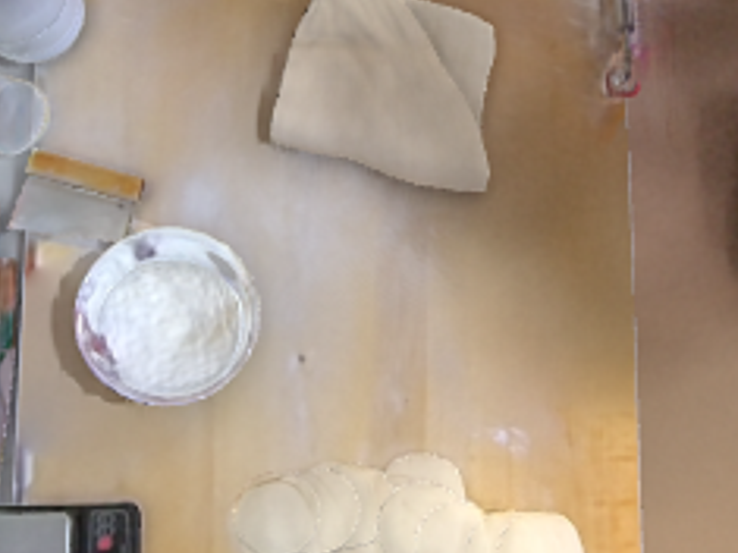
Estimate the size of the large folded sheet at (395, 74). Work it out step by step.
True size ≈ 26.2 cm
Endpoints: (292, 44), (483, 100)
Apparent size = sqrt((483 - 292)^2 + (100 - 44)^2) = 199 px
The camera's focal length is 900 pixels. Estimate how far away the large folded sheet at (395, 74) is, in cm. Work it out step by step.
Distance from the camera = focal length * true size / apparent size = 900 * 26.2 / 199 = 118.5 cm
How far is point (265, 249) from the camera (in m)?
1.206
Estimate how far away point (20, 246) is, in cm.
122.2
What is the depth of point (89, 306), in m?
1.114
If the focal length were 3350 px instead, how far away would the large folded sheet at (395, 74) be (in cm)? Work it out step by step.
Distance from the camera = focal length * true size / apparent size = 3350 * 26.2 / 199 = 441.1 cm
